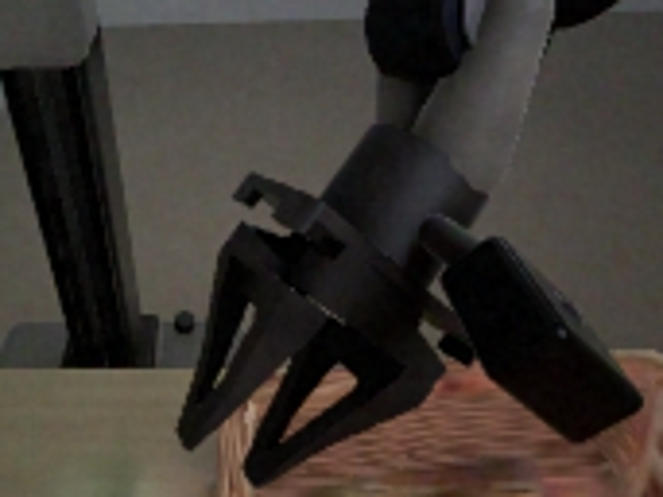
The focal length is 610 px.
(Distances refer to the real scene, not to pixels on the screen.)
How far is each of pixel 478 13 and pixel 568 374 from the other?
0.414 feet

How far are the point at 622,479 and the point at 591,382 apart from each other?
0.353 m

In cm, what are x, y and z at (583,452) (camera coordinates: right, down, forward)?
(16.9, 14.0, 48.8)

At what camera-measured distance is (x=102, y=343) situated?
36.52 inches

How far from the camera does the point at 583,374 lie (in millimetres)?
161

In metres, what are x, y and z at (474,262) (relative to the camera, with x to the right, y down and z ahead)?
(0.037, 0.002, 0.181)

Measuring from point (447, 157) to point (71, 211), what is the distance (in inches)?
24.81

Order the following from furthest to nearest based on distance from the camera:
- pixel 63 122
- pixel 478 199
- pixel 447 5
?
pixel 63 122 → pixel 478 199 → pixel 447 5

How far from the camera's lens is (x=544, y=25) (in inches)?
8.48

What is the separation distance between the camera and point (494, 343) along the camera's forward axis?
162mm

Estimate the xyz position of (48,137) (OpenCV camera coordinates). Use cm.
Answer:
(-33.7, -13.1, 65.2)

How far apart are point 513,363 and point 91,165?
2.102ft

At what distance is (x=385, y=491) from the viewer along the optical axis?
0.444 m

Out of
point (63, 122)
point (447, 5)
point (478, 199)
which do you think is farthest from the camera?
point (63, 122)

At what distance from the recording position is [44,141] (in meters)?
0.670

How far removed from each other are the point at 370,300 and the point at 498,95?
0.279ft

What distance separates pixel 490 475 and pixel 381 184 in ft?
1.005

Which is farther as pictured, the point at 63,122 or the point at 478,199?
the point at 63,122

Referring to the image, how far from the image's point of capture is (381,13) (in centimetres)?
24.1

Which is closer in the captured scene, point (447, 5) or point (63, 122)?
point (447, 5)

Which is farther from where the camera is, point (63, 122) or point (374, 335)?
point (63, 122)

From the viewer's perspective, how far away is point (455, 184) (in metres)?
0.233

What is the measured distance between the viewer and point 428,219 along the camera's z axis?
0.228 m
